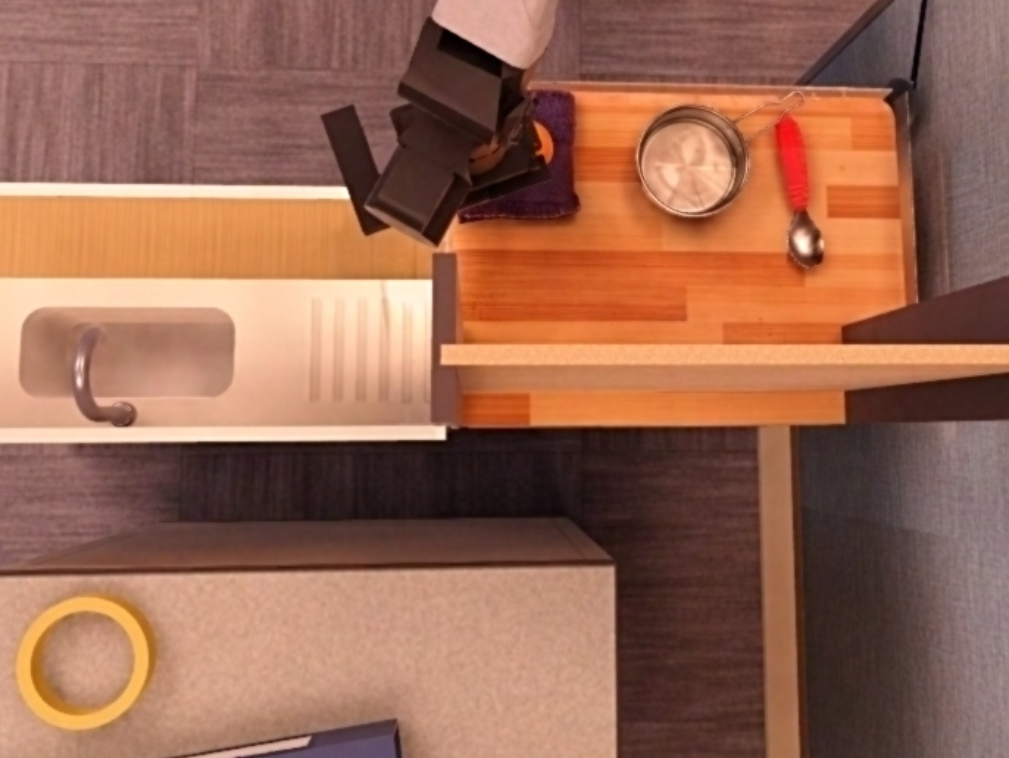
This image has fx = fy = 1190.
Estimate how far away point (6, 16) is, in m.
1.54
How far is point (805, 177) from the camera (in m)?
1.03
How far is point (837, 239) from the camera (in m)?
1.04
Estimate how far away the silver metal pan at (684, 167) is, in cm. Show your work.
Real span ≈ 8.3 cm
Opposite edges: (717, 110), (729, 205)
Span in pixels = sqrt((729 - 717)^2 + (205 - 110)^2) = 96 px
Depth = focal length * real span / span in pixels = 1190 * 8.3 / 96 = 102.9 cm
